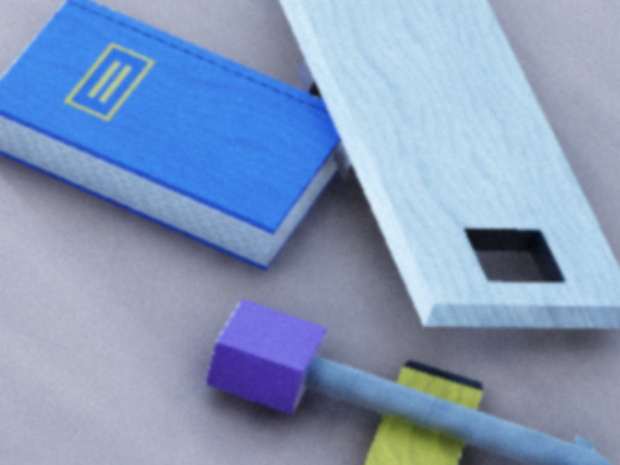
Prompt: Could you estimate how far the board at (x=425, y=102) is from the camera (feet)? Return JSON.
Response: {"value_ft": 4.1}

Prompt: What distance is the point at (x=74, y=216) from the camera at (feet)? Return JSON.
Response: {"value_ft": 4.0}

Prompt: Depth reading at the point at (x=381, y=296) (feet)? Return JSON.
Response: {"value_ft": 4.0}

Prompt: If I'm looking through this camera, how far away is the book at (x=168, y=126) (feet)? Return JSON.
Response: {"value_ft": 4.0}

Prompt: How far would I have to move to get from the rod at (x=283, y=357) to the book at (x=168, y=126) in a straight line (feet)? Return JSON.
Response: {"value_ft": 0.3}

Prompt: how far apart the board at (x=425, y=102) and the point at (x=587, y=349)
(Unit: feet) Return JSON.
Response: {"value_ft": 0.3}

Prompt: Where along the depth axis is the point at (x=587, y=349), counting from the camera (feet)? Return JSON.
Response: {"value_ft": 4.0}

